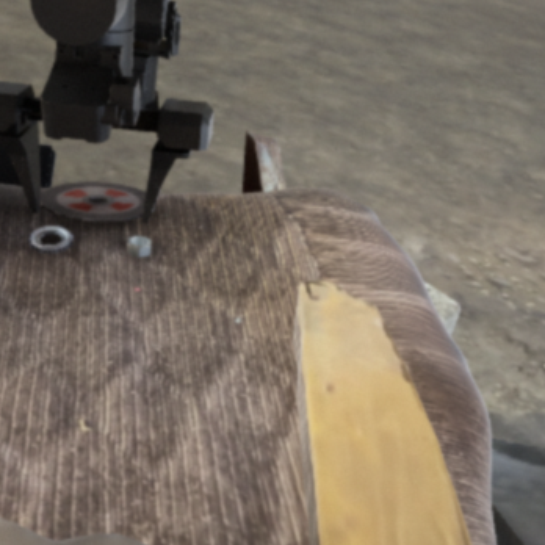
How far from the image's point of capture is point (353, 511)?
491 mm

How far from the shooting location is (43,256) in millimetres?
798

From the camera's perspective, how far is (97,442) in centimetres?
61.8

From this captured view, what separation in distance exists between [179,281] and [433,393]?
9.43 inches

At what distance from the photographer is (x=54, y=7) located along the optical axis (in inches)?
26.46

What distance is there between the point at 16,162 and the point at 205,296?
18.9cm

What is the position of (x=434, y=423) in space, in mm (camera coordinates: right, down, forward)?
(104, 97, 634)

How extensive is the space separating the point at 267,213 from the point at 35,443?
322 millimetres

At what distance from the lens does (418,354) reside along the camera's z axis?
27.20 inches

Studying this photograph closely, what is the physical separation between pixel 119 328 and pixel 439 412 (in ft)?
0.780

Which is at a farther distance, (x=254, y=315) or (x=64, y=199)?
(x=64, y=199)

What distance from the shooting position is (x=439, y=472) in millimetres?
520

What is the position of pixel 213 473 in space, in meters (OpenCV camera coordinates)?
(-0.035, 0.120, 0.599)

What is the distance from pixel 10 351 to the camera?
68.7 centimetres

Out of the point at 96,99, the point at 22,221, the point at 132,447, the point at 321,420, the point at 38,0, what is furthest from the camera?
the point at 22,221

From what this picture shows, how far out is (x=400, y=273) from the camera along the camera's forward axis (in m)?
0.798

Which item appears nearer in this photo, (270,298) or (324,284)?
(324,284)
